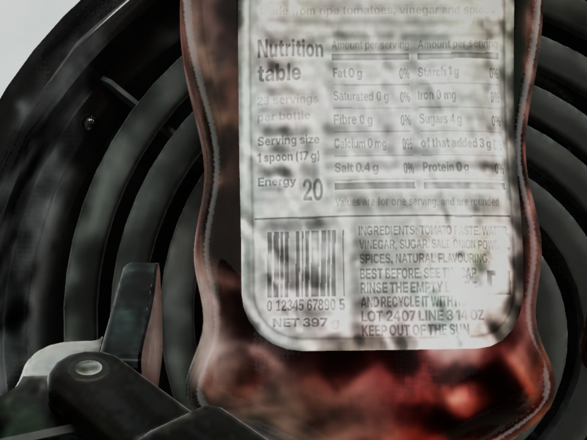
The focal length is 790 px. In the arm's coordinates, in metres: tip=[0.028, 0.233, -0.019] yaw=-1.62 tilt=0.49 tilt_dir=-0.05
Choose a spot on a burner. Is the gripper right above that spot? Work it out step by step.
Burner: pixel (85, 242)
Where the gripper would land: (341, 280)
Offset right in the image ≈ -0.065 m
Offset up in the image ≈ 0.010 m
Image right, in the arm's axes = (cos(yaw), sin(yaw)) = (cos(-1.62), sin(-1.62)) = (-0.049, -0.999)
Image up, in the arm's axes = (-sin(yaw), cos(yaw)) = (0.999, -0.049)
Move = offset right × image right + offset up × image up = -0.065 × (-0.049, -0.999) + 0.010 × (0.999, -0.049) = (0.013, 0.064) m
Goal = tip + move = (0.028, 0.233) + (0.013, 0.064) = (0.041, 0.297) m
Distance to move = √(0.013² + 0.064²) = 0.065 m
Lined up (within 0.02 m)? 0.065 ≥ 0.02, so no
